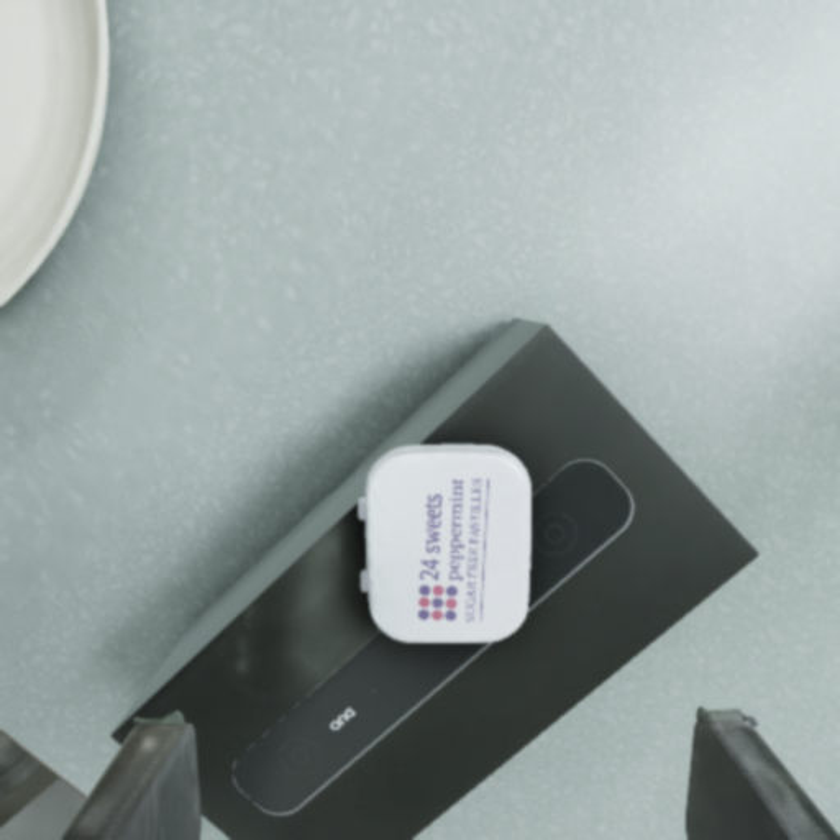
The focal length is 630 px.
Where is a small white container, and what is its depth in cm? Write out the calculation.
Location: (460, 494)
Opposite edges: (444, 445), (444, 642)
Apparent size = 642 - 445 = 197 px
Actual size ≈ 6.0 cm
Distance from the camera = focal length · actual size / apparent size = 630 · 6.0 / 197 = 19.2 cm
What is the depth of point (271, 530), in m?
0.279
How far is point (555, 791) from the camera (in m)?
0.301
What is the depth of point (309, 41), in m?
0.241
